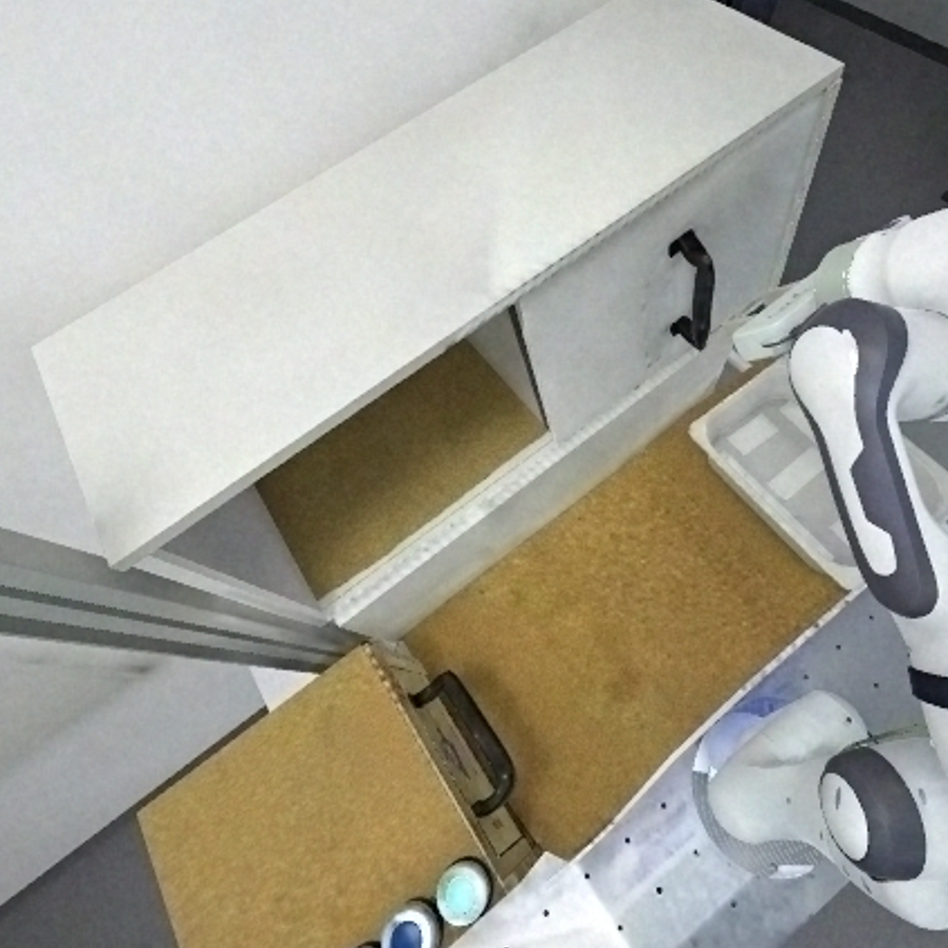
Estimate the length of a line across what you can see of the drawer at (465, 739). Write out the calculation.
True span ≈ 29.7 cm
Endpoints: (432, 680), (519, 835)
Span in the image = √((519 - 432)² + (835 - 680)²) = 178 px
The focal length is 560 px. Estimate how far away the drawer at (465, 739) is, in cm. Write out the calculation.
Distance = focal length · true span / span in the image = 560 · 29.7 / 178 = 93.4 cm
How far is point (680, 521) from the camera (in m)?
1.119
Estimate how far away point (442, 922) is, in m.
0.719
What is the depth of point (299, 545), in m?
0.945
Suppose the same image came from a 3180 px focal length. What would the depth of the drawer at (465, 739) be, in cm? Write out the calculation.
Distance = focal length · true span / span in the image = 3180 · 29.7 / 178 = 530.6 cm
